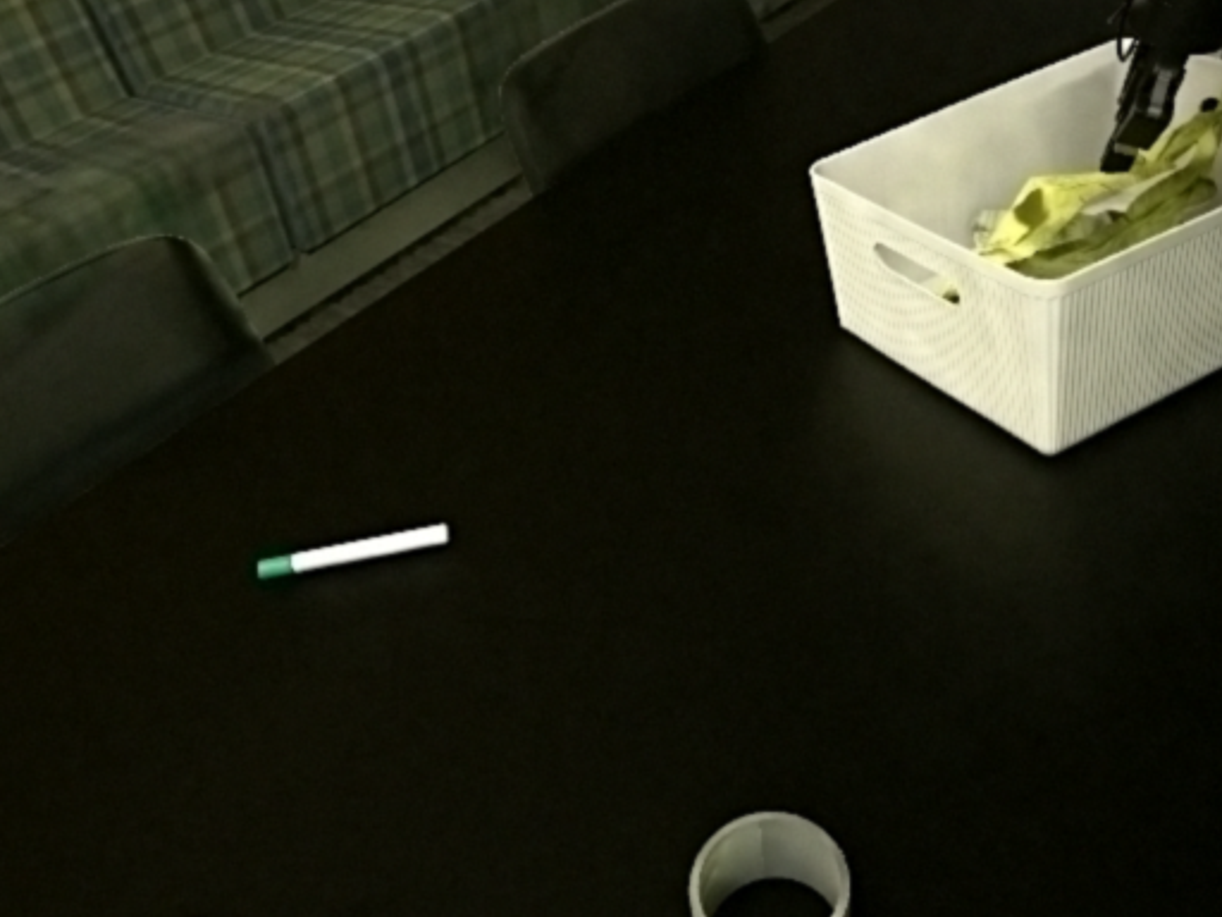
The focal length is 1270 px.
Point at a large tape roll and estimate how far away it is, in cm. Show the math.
Pixel: (731, 860)
Edge pixels: (692, 869), (847, 869)
Span in pixels = 847 - 692 = 155 px
Actual span ≈ 8.2 cm
Depth = focal length * actual span / span in pixels = 1270 * 8.2 / 155 = 67.2 cm
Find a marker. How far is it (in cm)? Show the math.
Pixel: (416, 540)
Edge pixels: (258, 570), (448, 532)
Span in pixels = sqrt((448 - 258)^2 + (570 - 532)^2) = 194 px
Actual span ≈ 15.7 cm
Depth = focal length * actual span / span in pixels = 1270 * 15.7 / 194 = 102.8 cm
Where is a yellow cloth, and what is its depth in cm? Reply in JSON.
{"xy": [1037, 206], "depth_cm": 106.7}
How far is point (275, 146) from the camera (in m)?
2.612
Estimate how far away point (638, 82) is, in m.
1.713
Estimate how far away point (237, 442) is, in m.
1.205
